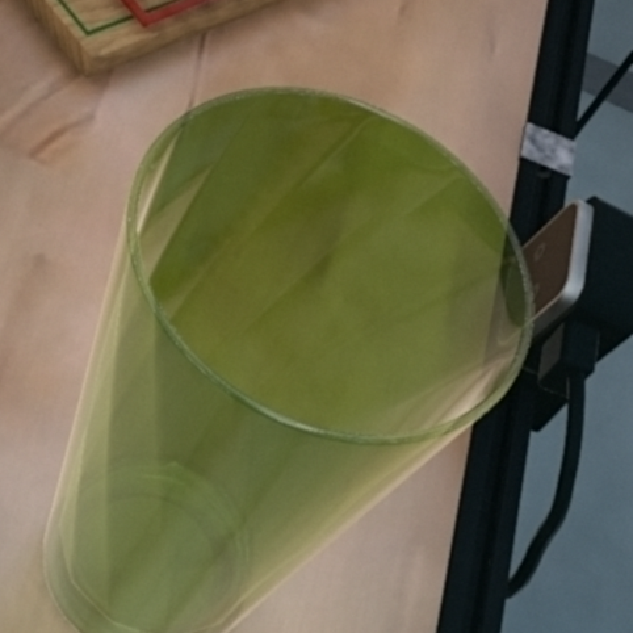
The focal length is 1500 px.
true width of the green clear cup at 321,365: 8 cm.
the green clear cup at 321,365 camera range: 38 cm.
